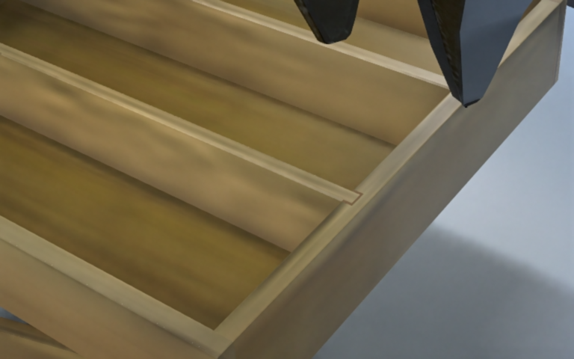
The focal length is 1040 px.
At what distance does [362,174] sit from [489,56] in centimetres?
9.4

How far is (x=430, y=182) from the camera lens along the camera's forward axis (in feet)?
1.152

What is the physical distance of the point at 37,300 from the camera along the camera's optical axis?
1.071 feet

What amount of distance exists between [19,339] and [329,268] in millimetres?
167

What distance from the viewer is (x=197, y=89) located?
1.403ft

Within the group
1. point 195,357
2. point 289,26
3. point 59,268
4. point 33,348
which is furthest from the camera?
point 33,348

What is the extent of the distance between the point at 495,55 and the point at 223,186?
0.344ft

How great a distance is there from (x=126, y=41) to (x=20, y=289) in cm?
16.1

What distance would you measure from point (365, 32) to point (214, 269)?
5.93 inches

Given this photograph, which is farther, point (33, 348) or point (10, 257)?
point (33, 348)

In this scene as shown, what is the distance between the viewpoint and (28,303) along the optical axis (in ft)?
1.090

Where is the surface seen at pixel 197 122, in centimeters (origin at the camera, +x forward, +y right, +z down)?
(41.1, -3.5, -2.2)

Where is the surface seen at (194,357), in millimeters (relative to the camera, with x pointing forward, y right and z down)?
(282, -25, 48)

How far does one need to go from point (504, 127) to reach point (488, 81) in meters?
0.087

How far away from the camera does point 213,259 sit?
0.351 metres

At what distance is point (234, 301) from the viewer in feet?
1.103

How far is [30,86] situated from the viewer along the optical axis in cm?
39.6

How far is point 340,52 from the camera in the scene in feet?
1.249

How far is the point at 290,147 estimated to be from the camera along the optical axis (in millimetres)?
394

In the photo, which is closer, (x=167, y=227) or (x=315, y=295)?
(x=315, y=295)

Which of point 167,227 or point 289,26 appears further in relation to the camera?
point 289,26

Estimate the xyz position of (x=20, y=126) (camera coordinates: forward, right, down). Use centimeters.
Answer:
(41.7, -10.6, -2.1)

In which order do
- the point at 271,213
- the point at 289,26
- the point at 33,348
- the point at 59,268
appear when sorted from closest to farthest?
the point at 59,268, the point at 271,213, the point at 289,26, the point at 33,348
